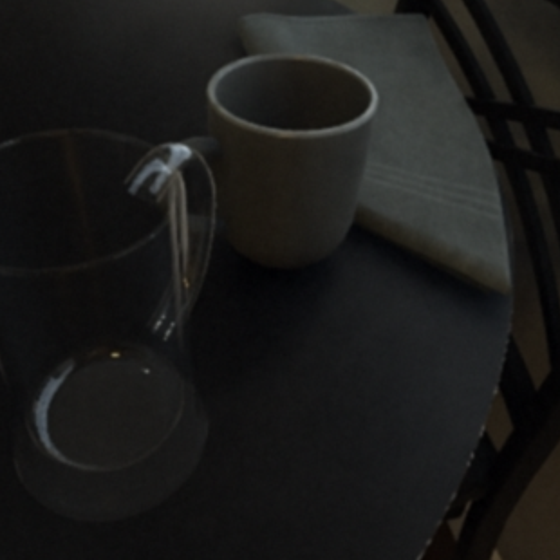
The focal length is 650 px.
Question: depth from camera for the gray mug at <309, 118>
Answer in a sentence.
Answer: The gray mug at <309, 118> sits about 0.400 m away.

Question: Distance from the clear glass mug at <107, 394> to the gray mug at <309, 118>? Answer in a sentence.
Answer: They're about 0.236 m apart.

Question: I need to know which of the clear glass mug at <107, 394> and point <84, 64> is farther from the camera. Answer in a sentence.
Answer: Point <84, 64> sits farther back.

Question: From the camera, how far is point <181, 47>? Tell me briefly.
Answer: Roughly 0.626 m from the viewpoint.

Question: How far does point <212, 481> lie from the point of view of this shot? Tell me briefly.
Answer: Depth: 0.296 m.

